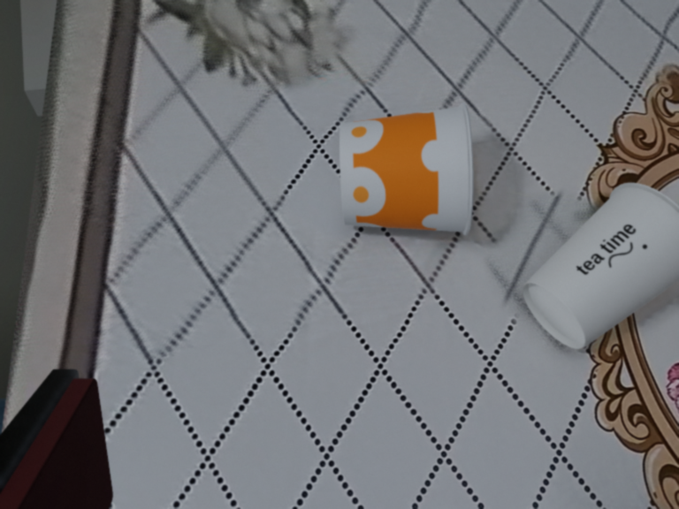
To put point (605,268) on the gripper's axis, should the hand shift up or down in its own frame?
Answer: To aim directly at point (605,268), the end effector must shift, in its own frame, down.
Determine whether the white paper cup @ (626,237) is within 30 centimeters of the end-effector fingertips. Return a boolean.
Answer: False
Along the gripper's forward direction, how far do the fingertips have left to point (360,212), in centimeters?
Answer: 33.7 centimeters from the fingertips.
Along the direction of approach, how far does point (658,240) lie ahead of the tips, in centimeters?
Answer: Close to 30.8 centimeters.
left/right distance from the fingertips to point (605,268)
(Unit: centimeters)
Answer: About 14.4 centimeters right.
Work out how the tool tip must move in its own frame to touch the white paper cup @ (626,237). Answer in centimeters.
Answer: It's 15.8 centimeters right, 8.4 centimeters down and 31.0 centimeters forward in the gripper's frame.
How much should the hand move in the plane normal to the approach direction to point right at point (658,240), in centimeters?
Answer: In the gripper frame, pointing the fingers straight at point (658,240) calls for a shift of 17.6 centimeters right and 8.5 centimeters down.
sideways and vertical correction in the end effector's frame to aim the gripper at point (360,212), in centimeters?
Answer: To line the gripper up with point (360,212) in its own frame, it should move 0.4 centimeters right and 7.8 centimeters down.
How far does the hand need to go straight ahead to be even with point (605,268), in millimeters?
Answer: Around 299 millimeters forward.
